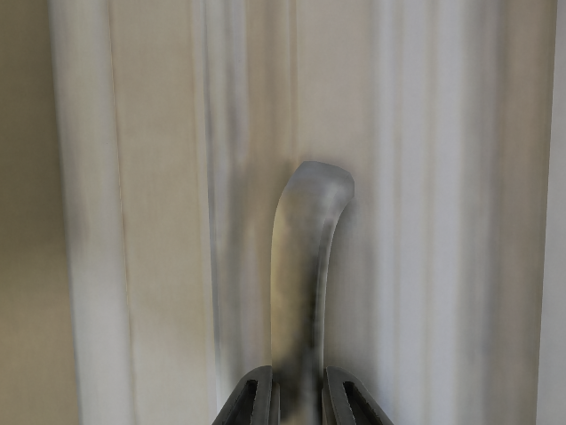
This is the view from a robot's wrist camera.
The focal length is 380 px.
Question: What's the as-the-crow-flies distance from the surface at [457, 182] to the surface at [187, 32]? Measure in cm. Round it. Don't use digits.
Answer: Nine centimetres.

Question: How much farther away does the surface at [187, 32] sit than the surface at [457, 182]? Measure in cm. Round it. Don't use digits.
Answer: Three centimetres.

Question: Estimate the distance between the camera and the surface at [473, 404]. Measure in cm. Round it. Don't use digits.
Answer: Nine centimetres.

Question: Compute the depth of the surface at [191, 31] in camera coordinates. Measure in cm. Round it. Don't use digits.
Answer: Eleven centimetres.

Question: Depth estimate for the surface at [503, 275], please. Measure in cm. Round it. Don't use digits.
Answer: Eight centimetres.

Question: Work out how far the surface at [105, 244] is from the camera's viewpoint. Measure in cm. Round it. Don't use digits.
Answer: Nineteen centimetres.

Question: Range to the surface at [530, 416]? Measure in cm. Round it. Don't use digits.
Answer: Eight centimetres.

